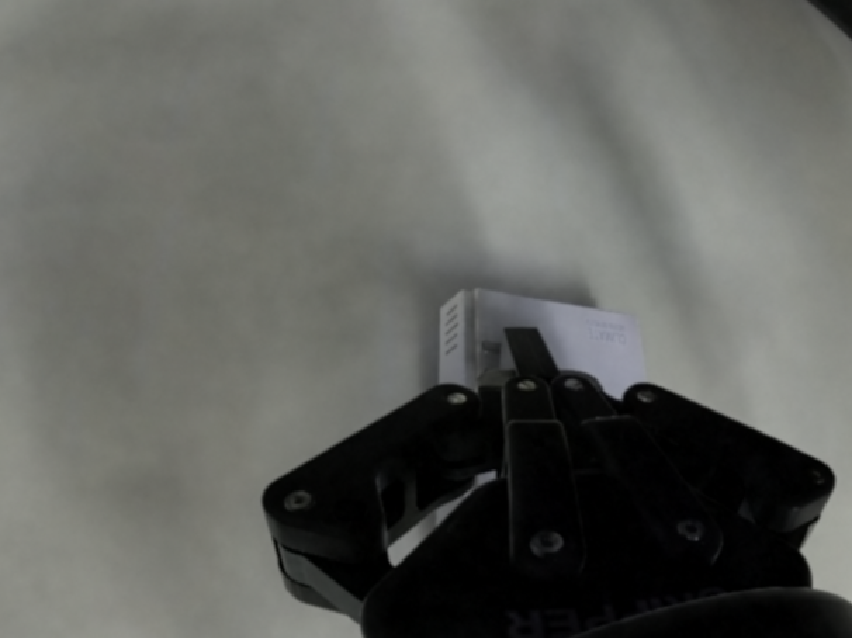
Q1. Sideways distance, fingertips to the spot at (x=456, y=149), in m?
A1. Left: 0.016 m.

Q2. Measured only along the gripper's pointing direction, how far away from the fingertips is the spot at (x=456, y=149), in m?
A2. 0.103 m.

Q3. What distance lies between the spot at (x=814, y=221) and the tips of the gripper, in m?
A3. 0.362 m.

